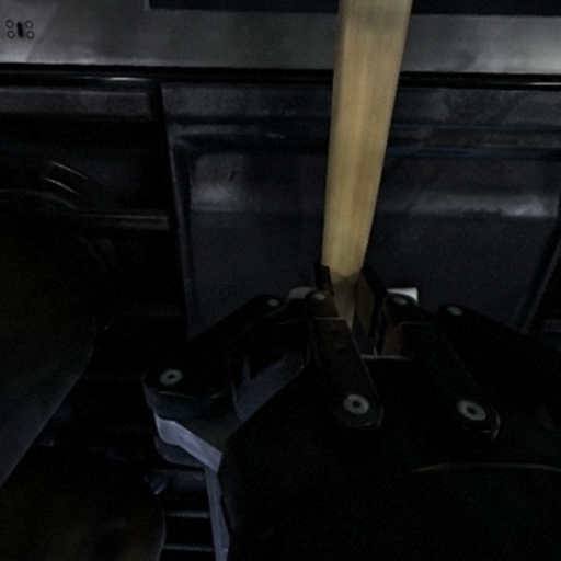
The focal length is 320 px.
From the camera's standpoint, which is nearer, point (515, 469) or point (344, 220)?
point (515, 469)

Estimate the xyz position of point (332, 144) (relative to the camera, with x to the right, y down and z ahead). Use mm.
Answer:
(22, -57, 133)

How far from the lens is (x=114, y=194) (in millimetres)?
236

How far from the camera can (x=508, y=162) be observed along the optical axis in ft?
0.583

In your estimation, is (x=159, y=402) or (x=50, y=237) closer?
(x=159, y=402)

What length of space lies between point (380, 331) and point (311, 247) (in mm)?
83

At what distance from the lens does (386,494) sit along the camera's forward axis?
38 mm

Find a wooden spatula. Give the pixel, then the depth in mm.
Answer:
(355, 133), 130 mm

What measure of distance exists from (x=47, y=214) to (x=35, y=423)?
0.379ft

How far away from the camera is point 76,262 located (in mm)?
230

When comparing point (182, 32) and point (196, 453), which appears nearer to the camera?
point (196, 453)

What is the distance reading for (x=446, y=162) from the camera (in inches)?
7.04

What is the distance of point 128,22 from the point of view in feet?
0.552

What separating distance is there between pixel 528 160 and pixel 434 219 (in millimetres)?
57

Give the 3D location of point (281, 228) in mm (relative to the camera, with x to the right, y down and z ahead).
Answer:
(0, -32, 195)

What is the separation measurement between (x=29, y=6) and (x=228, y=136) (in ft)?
0.407

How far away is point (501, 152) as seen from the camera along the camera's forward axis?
0.568ft

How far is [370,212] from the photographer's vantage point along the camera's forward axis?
145 millimetres
